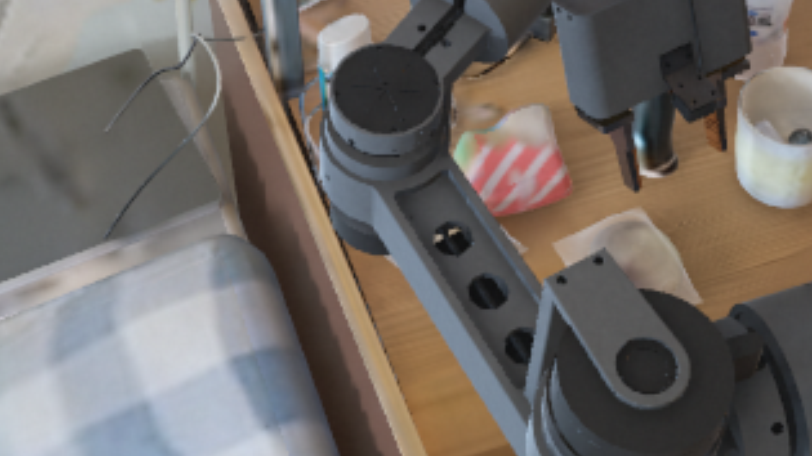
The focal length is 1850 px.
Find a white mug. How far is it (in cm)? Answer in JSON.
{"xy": [766, 96], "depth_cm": 149.4}
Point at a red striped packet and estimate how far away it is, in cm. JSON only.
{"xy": [503, 155], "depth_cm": 149.1}
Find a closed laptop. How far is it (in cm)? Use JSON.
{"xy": [39, 215], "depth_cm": 159.5}
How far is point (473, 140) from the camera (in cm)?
150.3
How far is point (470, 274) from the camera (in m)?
1.035
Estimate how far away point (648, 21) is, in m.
1.280
